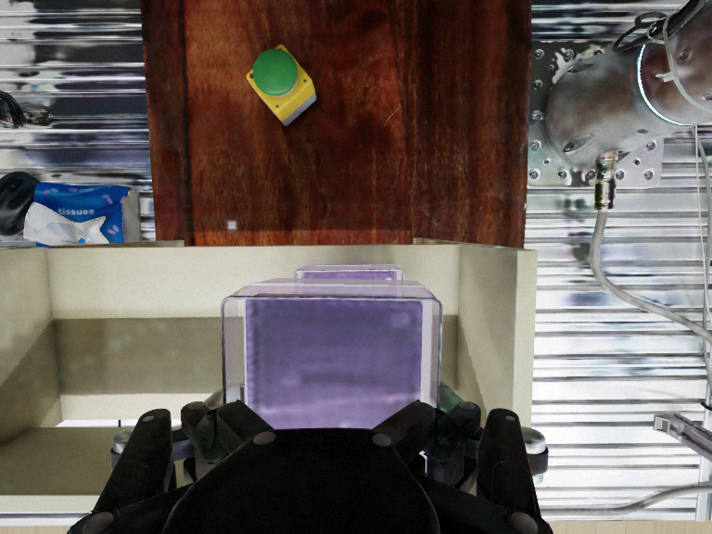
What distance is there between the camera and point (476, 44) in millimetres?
562

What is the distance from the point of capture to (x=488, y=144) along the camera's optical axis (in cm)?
57.3

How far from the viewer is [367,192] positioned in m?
0.58

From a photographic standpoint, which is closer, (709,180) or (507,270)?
(507,270)

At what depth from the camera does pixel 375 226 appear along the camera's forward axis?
0.59m

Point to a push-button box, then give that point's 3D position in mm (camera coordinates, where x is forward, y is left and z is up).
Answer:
(281, 72), at (477, 100, 260)

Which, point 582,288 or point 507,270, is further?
point 582,288

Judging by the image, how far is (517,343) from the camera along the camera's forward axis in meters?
0.21

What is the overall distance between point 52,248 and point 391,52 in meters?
0.52

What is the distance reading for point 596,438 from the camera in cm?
62.6

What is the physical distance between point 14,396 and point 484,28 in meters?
0.73

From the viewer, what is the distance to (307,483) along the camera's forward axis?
0.08 metres

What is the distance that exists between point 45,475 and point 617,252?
0.76m

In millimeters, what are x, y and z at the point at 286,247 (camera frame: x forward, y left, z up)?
(326, 64, 17)

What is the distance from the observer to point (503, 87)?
0.56 meters

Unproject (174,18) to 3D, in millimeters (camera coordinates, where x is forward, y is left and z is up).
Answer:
(559, 284, 390)

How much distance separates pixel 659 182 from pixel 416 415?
67.5 centimetres

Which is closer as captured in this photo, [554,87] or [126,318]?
[126,318]
